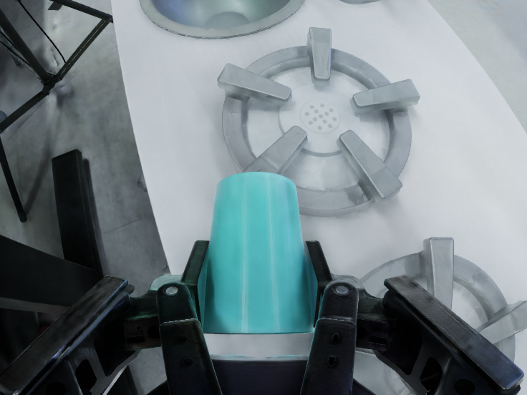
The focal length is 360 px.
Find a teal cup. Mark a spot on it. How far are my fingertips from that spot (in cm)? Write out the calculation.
Where the fingertips would meet: pixel (256, 256), depth: about 16.4 cm
Teal cup: pixel (268, 295), depth: about 12.7 cm
Forward = object depth - fingertip depth = 12.7 - 16.4 = -3.7 cm
Right of the fingertips: about 0.5 cm
Down from the fingertips: about 0.6 cm
Distance = sqrt(forward^2 + right^2 + down^2) = sqrt((-3.7)^2 + 0.5^2 + 0.6^2) = 3.8 cm
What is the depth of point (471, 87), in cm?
26.2
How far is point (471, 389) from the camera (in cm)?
6.8
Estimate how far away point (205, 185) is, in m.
0.226
